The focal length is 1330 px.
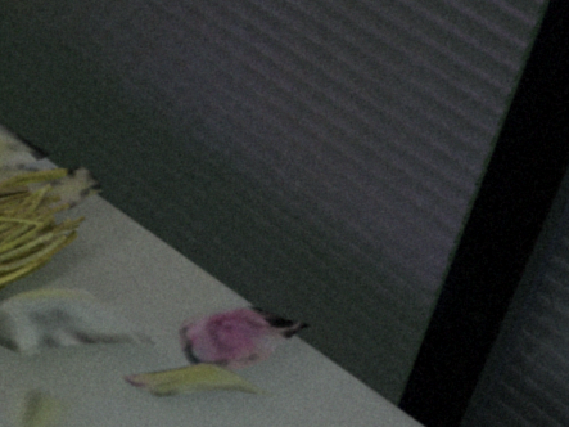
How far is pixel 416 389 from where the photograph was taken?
50.18 inches

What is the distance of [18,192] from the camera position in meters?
1.27

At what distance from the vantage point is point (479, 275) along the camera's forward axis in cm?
117.6

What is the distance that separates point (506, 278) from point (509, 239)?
0.04 meters

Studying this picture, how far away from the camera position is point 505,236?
114.3 centimetres

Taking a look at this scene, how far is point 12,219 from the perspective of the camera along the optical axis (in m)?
1.21

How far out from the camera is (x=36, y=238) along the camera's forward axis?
1224mm

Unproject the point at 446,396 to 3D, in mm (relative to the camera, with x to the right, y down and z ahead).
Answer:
(154, 173, 1251)

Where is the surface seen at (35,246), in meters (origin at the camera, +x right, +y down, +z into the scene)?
(-0.229, 0.030, 1.227)

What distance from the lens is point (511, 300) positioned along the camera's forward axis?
118.0 centimetres

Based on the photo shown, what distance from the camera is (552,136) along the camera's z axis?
3.538 ft

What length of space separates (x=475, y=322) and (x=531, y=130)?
0.20 metres

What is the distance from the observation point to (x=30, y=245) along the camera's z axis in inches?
47.07

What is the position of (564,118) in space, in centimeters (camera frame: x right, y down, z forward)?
(22.4, -7.5, 106.5)

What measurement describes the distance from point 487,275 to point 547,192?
106 mm
